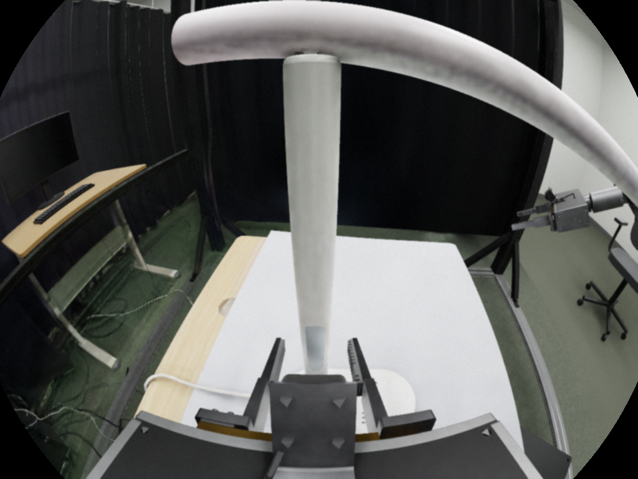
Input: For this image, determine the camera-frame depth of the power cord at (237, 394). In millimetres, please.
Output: 266
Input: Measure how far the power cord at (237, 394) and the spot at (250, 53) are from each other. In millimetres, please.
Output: 352
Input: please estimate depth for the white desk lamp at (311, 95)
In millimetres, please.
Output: 71
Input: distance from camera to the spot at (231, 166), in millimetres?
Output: 1295
